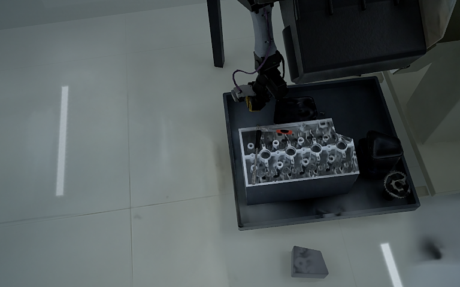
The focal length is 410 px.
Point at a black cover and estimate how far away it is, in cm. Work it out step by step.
Location: (375, 153)
Endpoints: (364, 150), (401, 145)
Apparent span = sqrt((401 - 364)**2 + (150 - 145)**2) = 37 px
Actual span ~ 12.8 cm
Depth = focal length * actual span / apparent span = 410 * 12.8 / 37 = 141.8 cm
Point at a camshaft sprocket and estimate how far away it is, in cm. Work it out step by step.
Location: (393, 177)
Endpoints: (389, 172), (405, 196)
Apparent span = sqrt((405 - 389)**2 + (196 - 172)**2) = 29 px
Actual span ~ 9.9 cm
Depth = focal length * actual span / apparent span = 410 * 9.9 / 29 = 140.0 cm
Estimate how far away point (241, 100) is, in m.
1.47
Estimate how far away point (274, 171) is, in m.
1.43
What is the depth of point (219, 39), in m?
1.77
